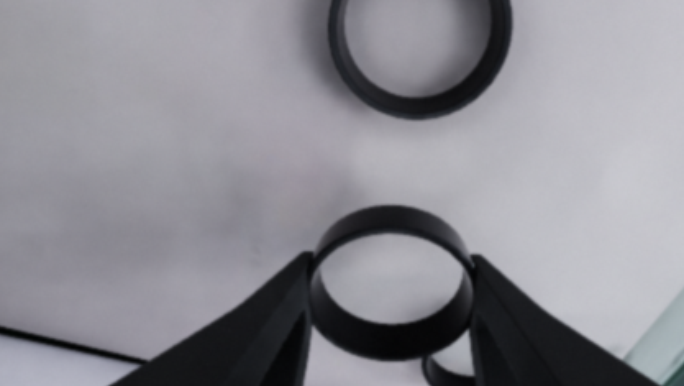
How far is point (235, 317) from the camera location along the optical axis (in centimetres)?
7.9

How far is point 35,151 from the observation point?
13.8cm

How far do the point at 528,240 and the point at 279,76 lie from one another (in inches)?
3.68

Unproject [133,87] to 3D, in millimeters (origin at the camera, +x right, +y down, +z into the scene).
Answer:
(-57, -30, 123)

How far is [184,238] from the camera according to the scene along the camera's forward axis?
0.490ft

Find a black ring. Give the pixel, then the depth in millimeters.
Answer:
(402, 344), 120 millimeters

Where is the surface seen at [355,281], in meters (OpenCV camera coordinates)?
(0.005, 0.030, 0.152)

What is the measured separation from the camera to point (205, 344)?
7.0 centimetres

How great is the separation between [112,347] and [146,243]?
0.181 feet

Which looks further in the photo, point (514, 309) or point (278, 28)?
point (278, 28)

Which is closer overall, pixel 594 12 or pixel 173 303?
pixel 594 12

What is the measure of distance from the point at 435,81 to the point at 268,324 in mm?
74

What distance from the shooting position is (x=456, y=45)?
0.107m

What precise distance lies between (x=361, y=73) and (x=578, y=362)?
82 mm

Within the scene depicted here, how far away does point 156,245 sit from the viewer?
152 mm

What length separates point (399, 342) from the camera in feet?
0.394

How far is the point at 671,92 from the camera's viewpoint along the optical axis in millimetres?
107

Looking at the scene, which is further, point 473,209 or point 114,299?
point 114,299
